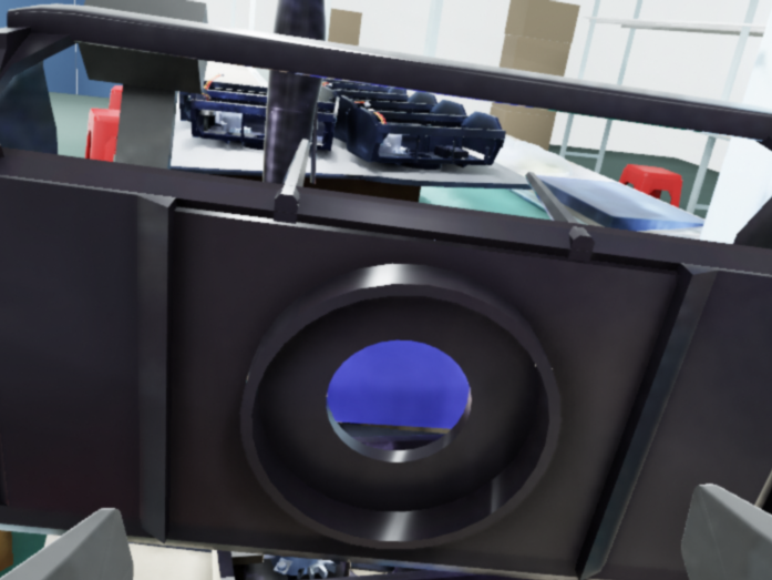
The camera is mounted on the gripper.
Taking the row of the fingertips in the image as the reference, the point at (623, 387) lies above it.
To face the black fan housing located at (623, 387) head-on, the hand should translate 4.4 centimetres to the right and 0.5 centimetres up.
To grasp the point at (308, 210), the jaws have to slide left.
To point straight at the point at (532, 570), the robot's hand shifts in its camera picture down.
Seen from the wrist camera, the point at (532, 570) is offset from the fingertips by 3.1 centimetres to the right.
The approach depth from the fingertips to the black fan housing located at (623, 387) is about 3.3 centimetres.
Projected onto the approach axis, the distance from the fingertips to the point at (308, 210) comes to 3.5 centimetres.
